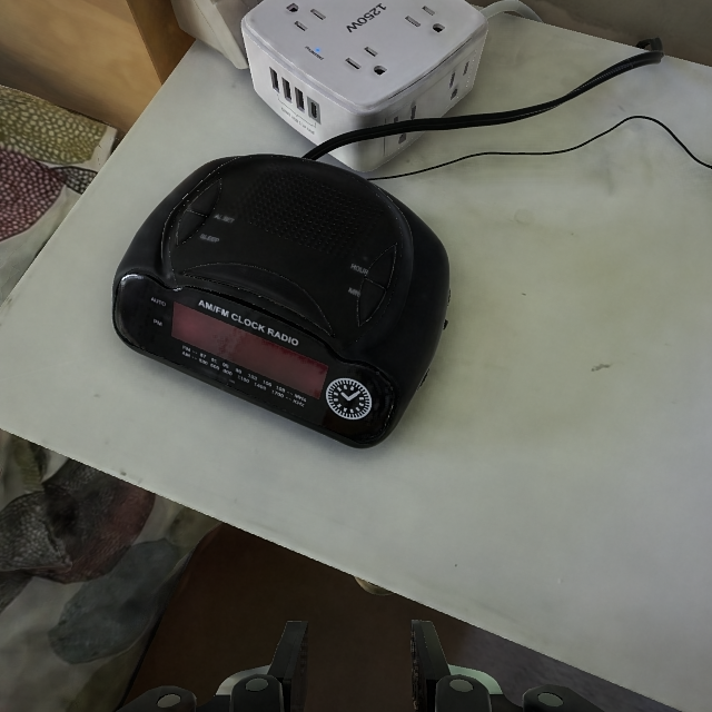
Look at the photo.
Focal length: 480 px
Estimate the sideways and vertical offset of the black power cord at (544, 107) from the gripper's line of sight. Answer in inches. Roughly is fine.
About 4 inches to the right and 9 inches up.
I'm trying to aim at the point at (20, 448) — tell me the sideways and up/down shift. Answer in inches. Roughly is fine.
12 inches to the left and 2 inches up in the end effector's frame.
How far left or right, up or down, and forward or back must the fingertips move to reach the point at (223, 295) (inches)? Roughly is fine.
2 inches to the left, 5 inches up and 1 inch forward to reach the point at (223, 295).
how much distance between gripper fingers and the point at (327, 177)
Answer in inches. Roughly is fine.
7 inches away.
